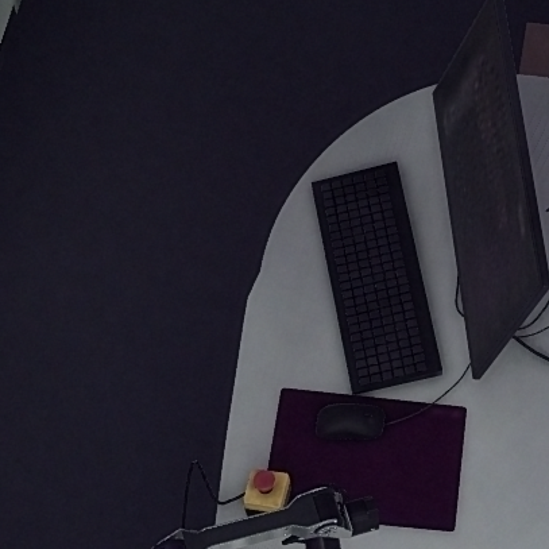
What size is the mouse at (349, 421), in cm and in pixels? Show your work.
Actual size ≈ 12.5 cm
Opposite edges: (317, 421), (384, 421)
Size in the image = 384 − 317 = 67 px
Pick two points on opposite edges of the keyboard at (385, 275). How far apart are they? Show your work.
Actual size ≈ 17.4 cm
Opposite edges: (331, 287), (419, 268)
Size in the image = √((419 − 331)² + (287 − 268)²) = 90 px
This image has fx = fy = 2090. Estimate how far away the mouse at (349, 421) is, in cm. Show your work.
Distance = focal length × actual size / size in the image = 2090 × 12.5 / 67 = 389.9 cm
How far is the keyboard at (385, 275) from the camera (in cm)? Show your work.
Distance = focal length × actual size / size in the image = 2090 × 17.4 / 90 = 404.1 cm
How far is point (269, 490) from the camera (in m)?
3.758
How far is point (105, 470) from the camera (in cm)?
465.4
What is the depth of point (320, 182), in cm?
414.8
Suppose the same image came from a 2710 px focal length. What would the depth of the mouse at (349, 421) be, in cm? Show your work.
Distance = focal length × actual size / size in the image = 2710 × 12.5 / 67 = 505.6 cm
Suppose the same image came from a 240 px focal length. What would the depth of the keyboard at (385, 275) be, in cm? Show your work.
Distance = focal length × actual size / size in the image = 240 × 17.4 / 90 = 46.4 cm
